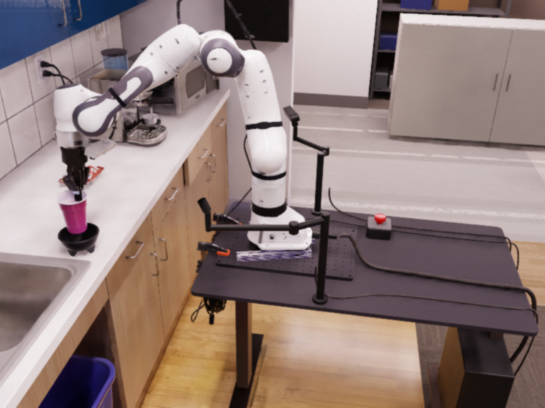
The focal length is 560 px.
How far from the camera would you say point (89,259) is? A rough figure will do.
1.8 metres
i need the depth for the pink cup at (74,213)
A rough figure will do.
1.7 metres
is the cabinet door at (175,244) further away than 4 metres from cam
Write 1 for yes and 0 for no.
0
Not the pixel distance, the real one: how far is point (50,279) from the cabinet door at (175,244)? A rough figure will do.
0.9 metres
